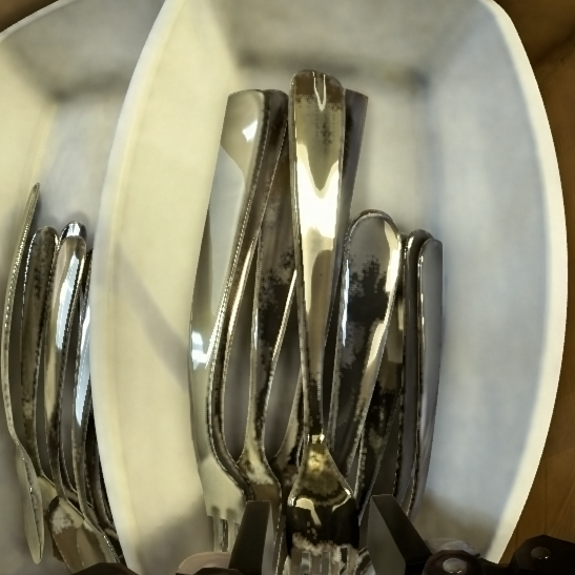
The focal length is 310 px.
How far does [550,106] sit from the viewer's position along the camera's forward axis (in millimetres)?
80

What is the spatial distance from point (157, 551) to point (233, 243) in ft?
0.29

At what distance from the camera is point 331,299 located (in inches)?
3.55

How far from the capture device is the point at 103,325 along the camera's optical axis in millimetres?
51

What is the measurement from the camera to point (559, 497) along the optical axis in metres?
0.06

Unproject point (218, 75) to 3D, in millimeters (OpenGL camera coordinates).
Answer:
(-23, 72, -87)

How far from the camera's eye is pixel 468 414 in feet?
0.23

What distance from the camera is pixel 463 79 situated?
0.08m

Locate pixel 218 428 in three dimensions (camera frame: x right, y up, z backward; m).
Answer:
(-0.021, -0.041, -0.083)

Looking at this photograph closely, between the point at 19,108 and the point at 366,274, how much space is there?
0.520 ft

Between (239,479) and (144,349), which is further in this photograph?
(239,479)

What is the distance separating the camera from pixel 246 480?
8.7cm

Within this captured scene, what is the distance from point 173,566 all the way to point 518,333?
0.374 feet

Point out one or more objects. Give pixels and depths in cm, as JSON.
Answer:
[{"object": "fork", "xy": [330, 502], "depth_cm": 7.2}]

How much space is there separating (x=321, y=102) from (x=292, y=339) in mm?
80

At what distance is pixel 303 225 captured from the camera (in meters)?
0.09
